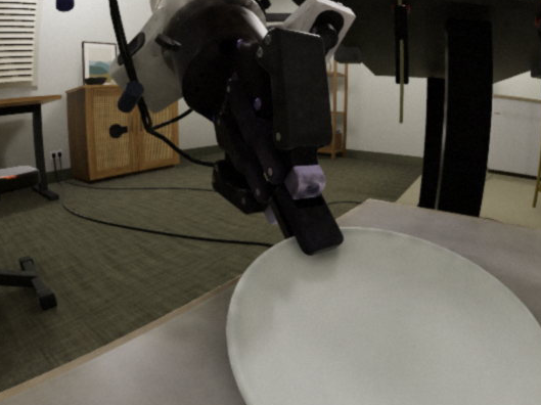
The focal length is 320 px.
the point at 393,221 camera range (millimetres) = 292
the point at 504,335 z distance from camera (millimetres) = 110
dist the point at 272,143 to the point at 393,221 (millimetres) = 182
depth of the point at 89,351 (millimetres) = 655
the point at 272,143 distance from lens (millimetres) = 160
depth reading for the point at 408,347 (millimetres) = 109
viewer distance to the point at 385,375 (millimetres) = 97
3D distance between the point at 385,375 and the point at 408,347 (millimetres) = 19
